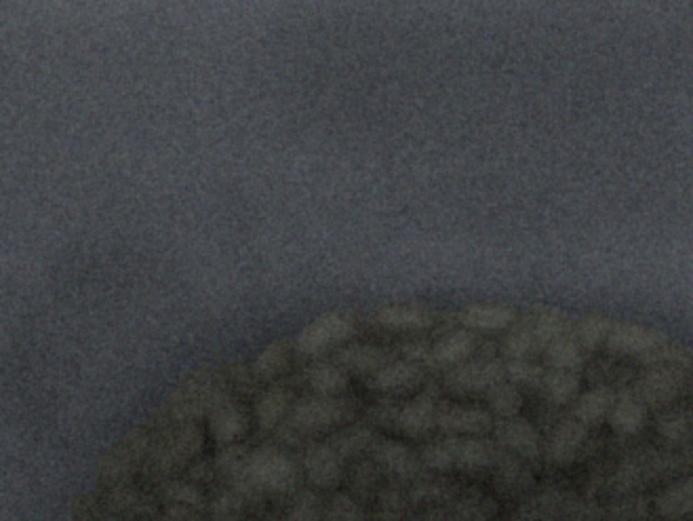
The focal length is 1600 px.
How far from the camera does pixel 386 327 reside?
0.404ft

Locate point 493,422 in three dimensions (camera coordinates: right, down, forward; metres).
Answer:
(0.011, 0.012, 0.117)

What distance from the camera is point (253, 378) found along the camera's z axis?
4.80 inches

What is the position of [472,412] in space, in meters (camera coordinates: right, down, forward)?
(0.009, 0.011, 0.117)

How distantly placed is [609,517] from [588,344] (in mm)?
14

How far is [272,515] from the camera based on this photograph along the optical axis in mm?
117

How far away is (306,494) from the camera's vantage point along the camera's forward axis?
115 mm

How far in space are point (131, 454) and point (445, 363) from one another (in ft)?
0.08

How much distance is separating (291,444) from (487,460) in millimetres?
15

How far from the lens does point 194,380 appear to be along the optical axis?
120mm

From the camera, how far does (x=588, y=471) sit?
0.12 metres

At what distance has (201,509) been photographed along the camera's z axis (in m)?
0.12

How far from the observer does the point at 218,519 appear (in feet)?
0.38

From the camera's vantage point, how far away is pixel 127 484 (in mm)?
117

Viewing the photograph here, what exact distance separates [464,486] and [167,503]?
2.2 centimetres

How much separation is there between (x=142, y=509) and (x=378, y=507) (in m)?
0.02

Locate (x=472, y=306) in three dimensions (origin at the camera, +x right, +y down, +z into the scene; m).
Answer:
(0.010, 0.004, 0.124)

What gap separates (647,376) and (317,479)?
2.6cm
